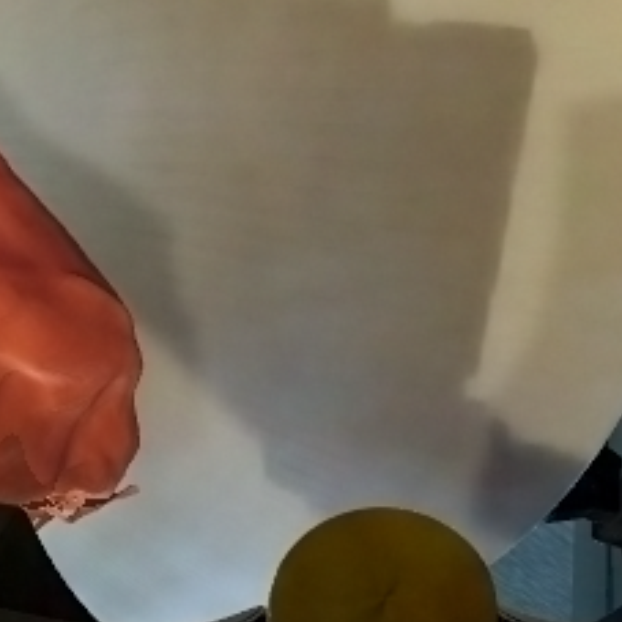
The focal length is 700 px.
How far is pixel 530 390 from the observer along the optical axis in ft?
0.668

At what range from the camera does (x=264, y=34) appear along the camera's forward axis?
5.97 inches

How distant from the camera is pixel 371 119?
15.9 cm

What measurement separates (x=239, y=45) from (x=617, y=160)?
0.306ft

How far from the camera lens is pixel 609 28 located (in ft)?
0.416

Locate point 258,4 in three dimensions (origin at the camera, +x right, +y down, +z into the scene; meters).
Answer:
(-0.013, -0.069, 0.147)

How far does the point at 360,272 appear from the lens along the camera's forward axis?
7.53 inches

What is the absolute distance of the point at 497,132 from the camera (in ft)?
0.496

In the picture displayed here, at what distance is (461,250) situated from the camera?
176 mm

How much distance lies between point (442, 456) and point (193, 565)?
0.638ft

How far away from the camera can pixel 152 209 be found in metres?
0.199

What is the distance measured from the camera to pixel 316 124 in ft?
0.538

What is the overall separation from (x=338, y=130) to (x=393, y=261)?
41mm

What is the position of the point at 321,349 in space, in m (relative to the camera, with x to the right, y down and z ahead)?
(0.003, 0.012, 0.217)

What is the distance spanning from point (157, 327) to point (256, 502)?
0.102 m

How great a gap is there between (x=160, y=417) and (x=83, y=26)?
0.517 ft

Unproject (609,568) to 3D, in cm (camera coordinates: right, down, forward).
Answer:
(53.9, 50.1, 116.3)

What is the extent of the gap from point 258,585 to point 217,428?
5.55 inches
